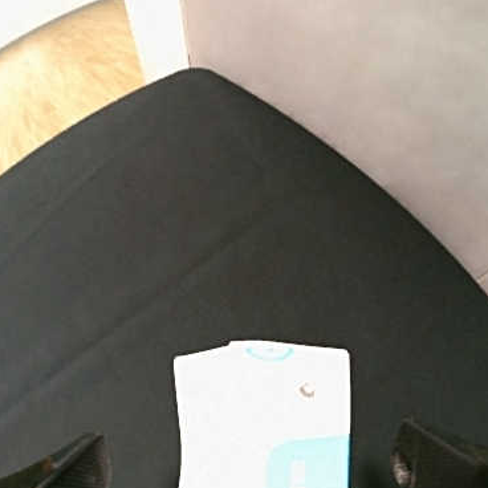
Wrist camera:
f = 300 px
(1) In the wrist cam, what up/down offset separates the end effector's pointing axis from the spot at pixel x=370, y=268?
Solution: 5.2 centimeters up in the wrist view.
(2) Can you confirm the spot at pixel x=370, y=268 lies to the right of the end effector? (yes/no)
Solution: Yes
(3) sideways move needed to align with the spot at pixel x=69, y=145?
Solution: My estimate is 17.3 centimeters to the left.
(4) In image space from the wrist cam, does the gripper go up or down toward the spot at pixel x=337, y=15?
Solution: Go up.
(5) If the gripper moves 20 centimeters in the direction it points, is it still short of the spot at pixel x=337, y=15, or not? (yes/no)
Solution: No
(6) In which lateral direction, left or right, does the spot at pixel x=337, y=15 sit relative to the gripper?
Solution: Pretty sure it's right.
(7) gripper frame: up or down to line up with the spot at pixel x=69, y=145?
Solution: You'd move up.
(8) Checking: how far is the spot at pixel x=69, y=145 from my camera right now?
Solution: Roughly 25.9 centimeters.
